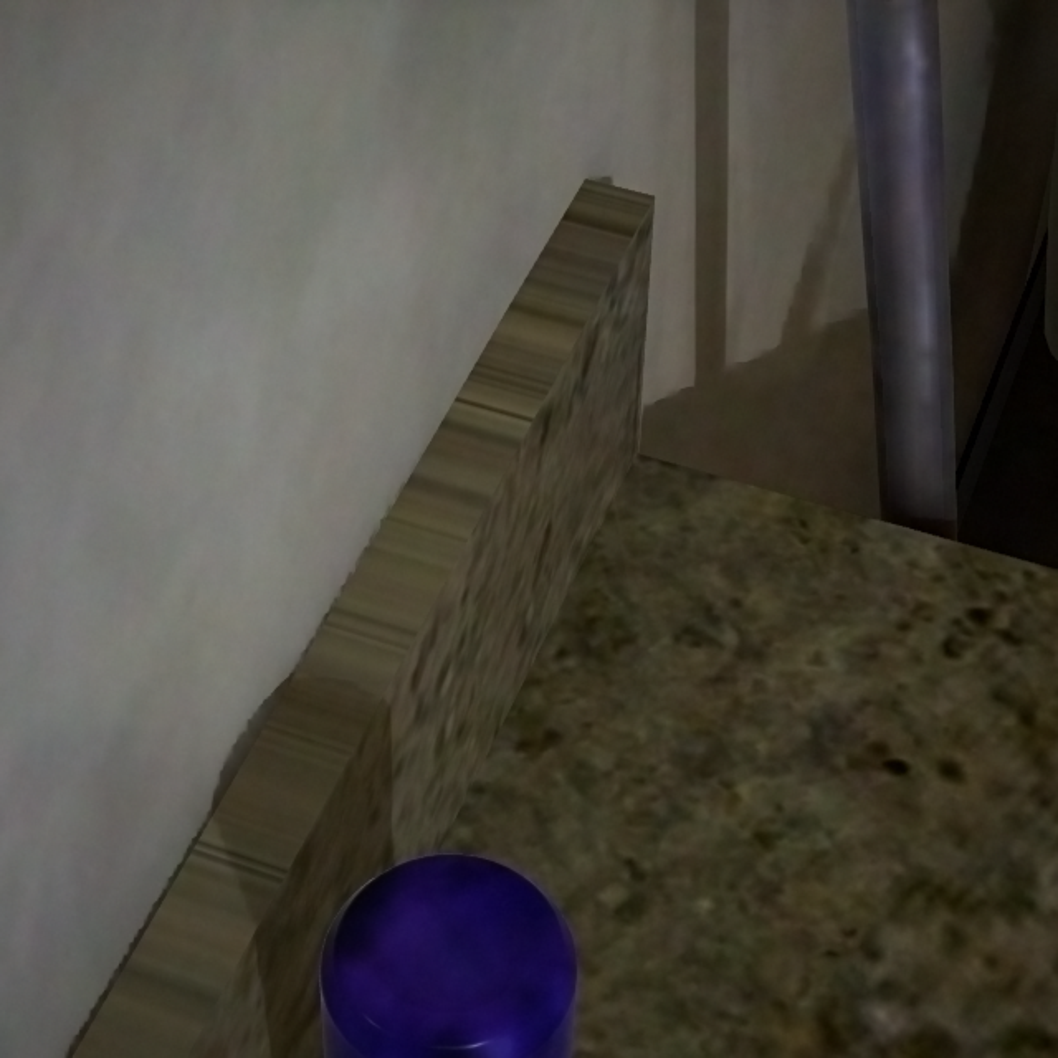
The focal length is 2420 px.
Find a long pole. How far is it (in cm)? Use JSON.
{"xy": [913, 288], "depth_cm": 51.6}
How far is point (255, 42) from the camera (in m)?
0.330
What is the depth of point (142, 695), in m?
0.356
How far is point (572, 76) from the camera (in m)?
0.482
